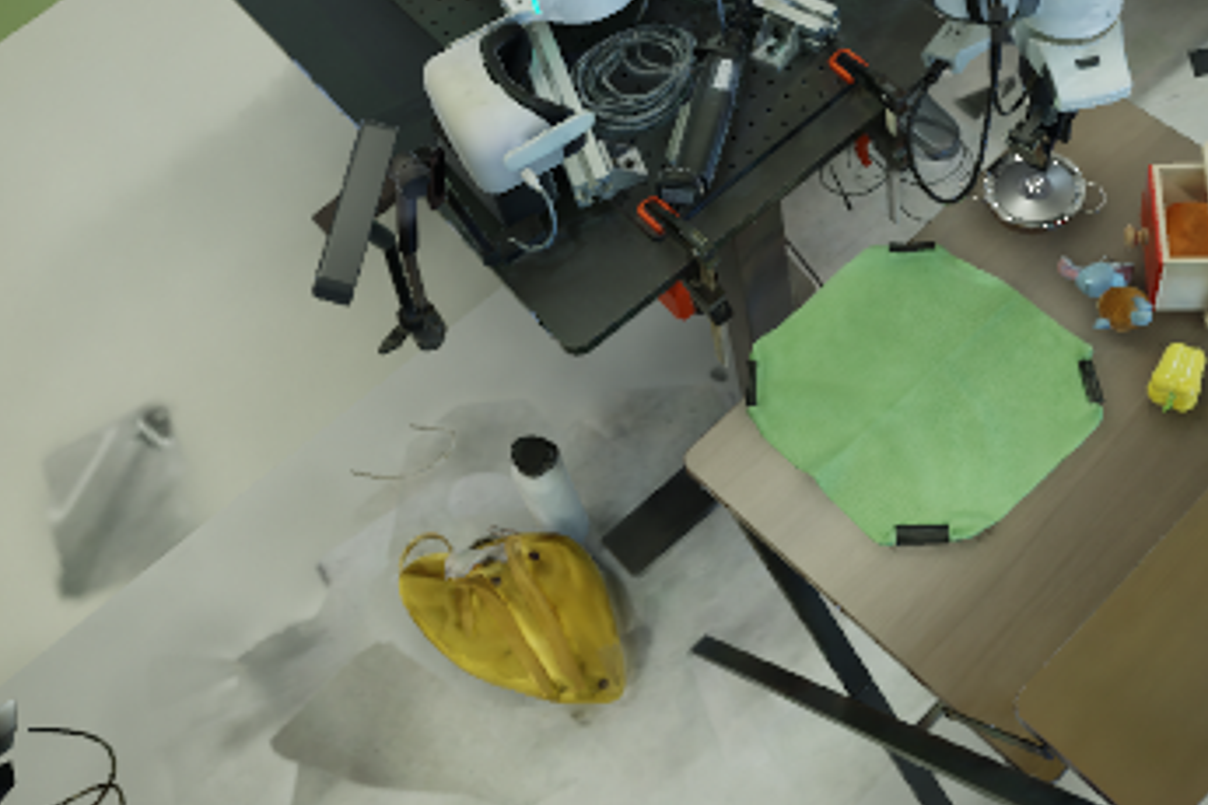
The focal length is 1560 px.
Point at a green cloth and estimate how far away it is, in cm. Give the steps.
Pixel: (894, 418)
Opposite edges: (823, 287), (1029, 493)
Size in the image = sqrt((1029 - 823)**2 + (493 - 287)**2) = 291 px
Physical size ~ 29.6 cm
Distance = focal length * physical size / size in the image = 1560 * 29.6 / 291 = 158.7 cm
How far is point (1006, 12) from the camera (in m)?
1.268
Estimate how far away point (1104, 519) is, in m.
1.443
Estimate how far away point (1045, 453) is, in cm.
148.4
